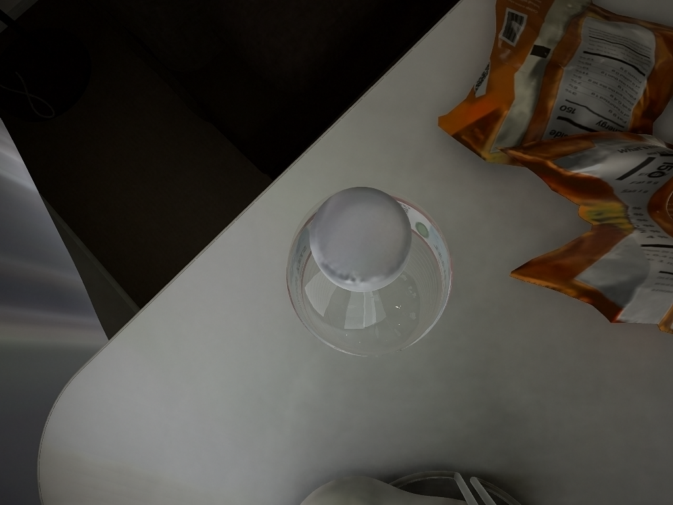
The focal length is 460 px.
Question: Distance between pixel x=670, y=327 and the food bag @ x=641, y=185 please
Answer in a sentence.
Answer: In the real scene, pixel x=670, y=327 and the food bag @ x=641, y=185 are separated by 7.8 centimeters, point to point.

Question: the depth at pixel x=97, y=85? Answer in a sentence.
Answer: By my estimate, pixel x=97, y=85 is 127.6 centimeters from the camera.

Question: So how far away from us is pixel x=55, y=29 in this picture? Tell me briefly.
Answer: From the lens, pixel x=55, y=29 is about 130.3 centimeters away.

